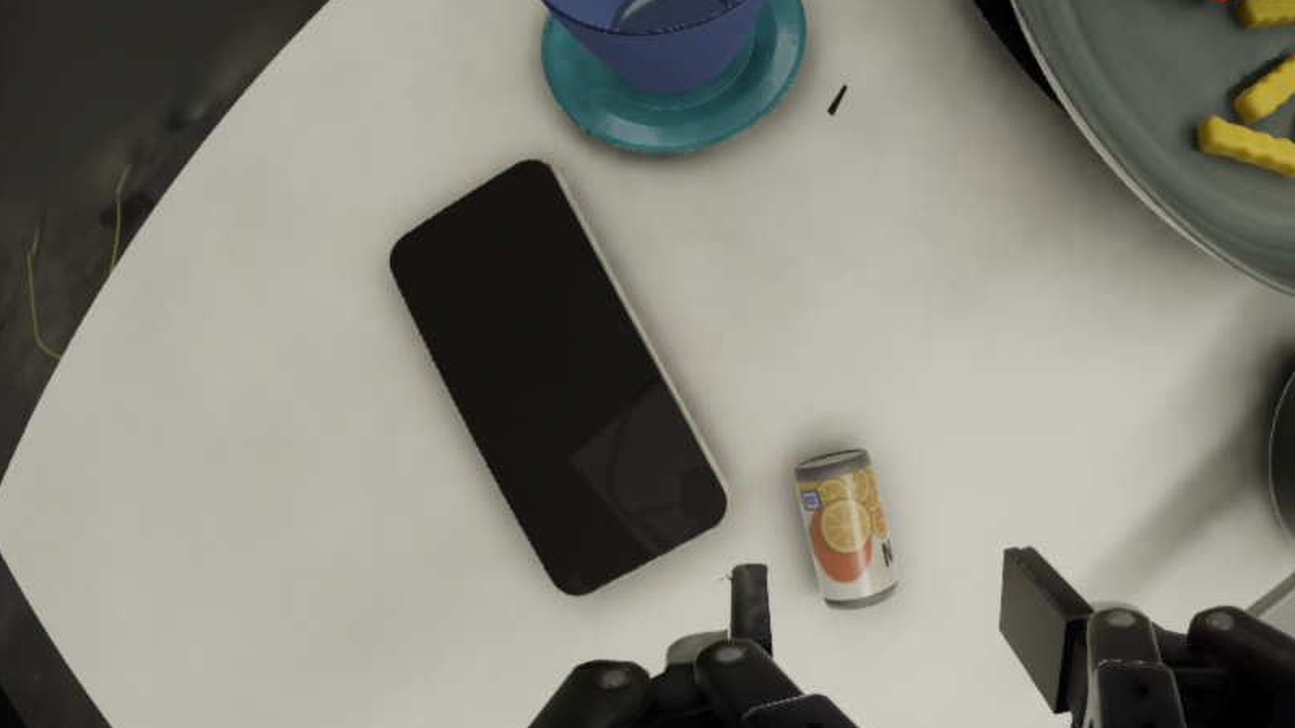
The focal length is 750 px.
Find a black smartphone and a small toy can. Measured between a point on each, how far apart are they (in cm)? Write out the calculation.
Black smartphone: pixel (559, 350), depth ≈ 25.1 cm
Small toy can: pixel (844, 480), depth ≈ 24.2 cm
Gap in the image plane ≈ 10.6 cm
Depth gap = 25.1 - 24.2 = 0.9 cm
Distance = √(gap in the image plane² + depth gap²) = √(10.6² + 0.9²) = 10.6 cm
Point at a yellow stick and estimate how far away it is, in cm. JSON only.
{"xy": [1253, 7], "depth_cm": 21.0}
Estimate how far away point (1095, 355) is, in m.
0.27
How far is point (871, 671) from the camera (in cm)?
27.7
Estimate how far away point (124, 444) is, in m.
0.27
